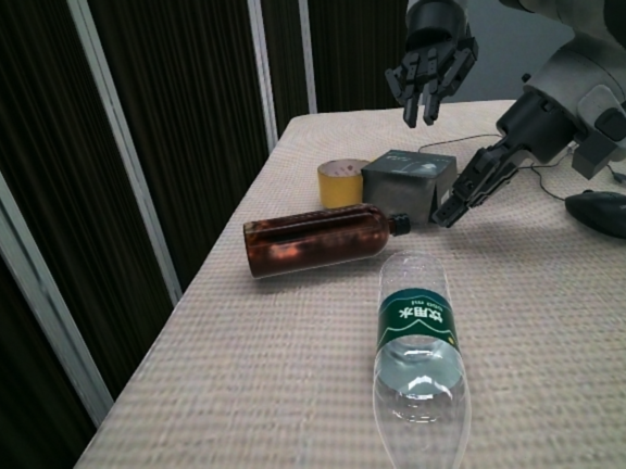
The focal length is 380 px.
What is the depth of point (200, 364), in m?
0.340
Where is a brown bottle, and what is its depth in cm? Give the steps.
Position in the image: (273, 255)
Edges: (246, 251), (394, 223)
Span in the image = √((394 - 246)² + (251 - 223)²) = 151 px
Actual span ≈ 17.4 cm
Depth = focal length · actual span / span in the image = 380 · 17.4 / 151 = 43.8 cm
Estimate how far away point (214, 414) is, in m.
0.293
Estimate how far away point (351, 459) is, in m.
0.255
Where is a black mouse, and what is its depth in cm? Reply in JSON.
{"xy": [595, 207], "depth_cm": 47.6}
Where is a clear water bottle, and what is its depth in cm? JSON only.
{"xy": [417, 429], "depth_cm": 21.2}
